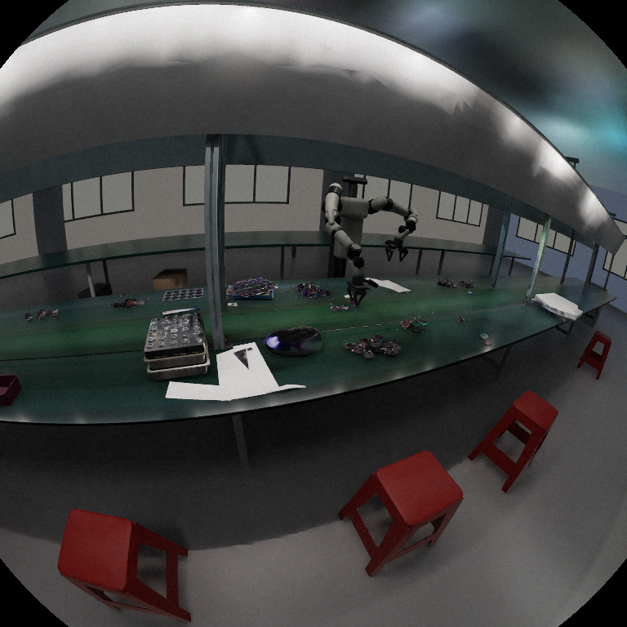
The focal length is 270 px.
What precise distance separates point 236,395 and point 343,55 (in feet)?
3.348

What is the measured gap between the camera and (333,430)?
153.9cm

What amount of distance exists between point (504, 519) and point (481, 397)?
3.522ft

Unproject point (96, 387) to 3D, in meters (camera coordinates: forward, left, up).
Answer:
(0.643, 0.673, -0.229)

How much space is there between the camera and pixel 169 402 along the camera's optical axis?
25.83 inches

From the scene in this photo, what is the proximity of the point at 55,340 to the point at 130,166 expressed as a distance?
0.834 metres

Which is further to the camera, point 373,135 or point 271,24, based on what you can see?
point 373,135

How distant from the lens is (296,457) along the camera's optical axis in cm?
134.0

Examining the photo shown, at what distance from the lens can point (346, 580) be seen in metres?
0.725

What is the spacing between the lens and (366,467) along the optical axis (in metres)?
1.295

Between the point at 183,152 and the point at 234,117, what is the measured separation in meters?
0.549

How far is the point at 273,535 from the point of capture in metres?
0.915

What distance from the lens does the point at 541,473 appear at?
1088 millimetres

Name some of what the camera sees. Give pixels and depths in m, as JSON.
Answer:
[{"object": "black bag", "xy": [295, 336], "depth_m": 0.956}, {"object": "stool", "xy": [113, 544], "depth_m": 0.424}, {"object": "circuit panel", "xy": [257, 284], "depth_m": 1.411}, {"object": "white sheet", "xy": [232, 373], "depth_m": 0.804}]

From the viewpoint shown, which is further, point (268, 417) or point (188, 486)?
point (268, 417)

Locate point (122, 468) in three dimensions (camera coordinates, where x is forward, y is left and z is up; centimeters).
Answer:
(106.2, 103.6, -83.8)

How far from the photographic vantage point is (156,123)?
0.531 m

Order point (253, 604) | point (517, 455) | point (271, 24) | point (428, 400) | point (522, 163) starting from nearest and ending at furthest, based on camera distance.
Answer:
1. point (271, 24)
2. point (253, 604)
3. point (522, 163)
4. point (517, 455)
5. point (428, 400)
